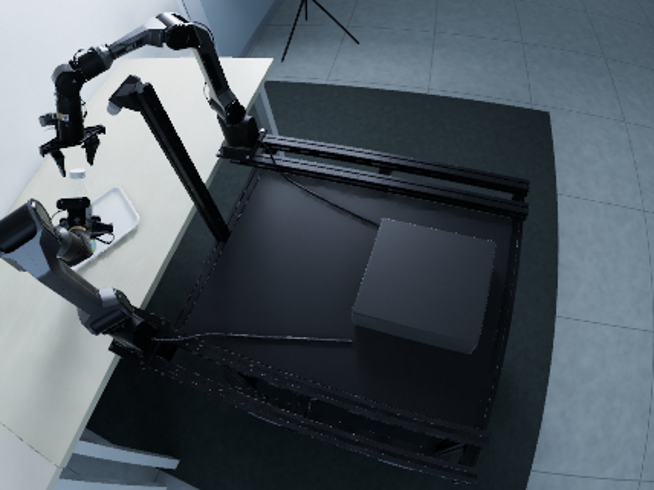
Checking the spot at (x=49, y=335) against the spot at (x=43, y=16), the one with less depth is the spot at (x=49, y=335).
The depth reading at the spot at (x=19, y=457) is 763 millimeters.
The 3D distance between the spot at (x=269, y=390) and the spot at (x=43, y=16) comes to 1437 millimeters.
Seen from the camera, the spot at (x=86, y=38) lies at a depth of 1324 millimeters.
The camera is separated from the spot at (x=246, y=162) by 1170 millimeters.
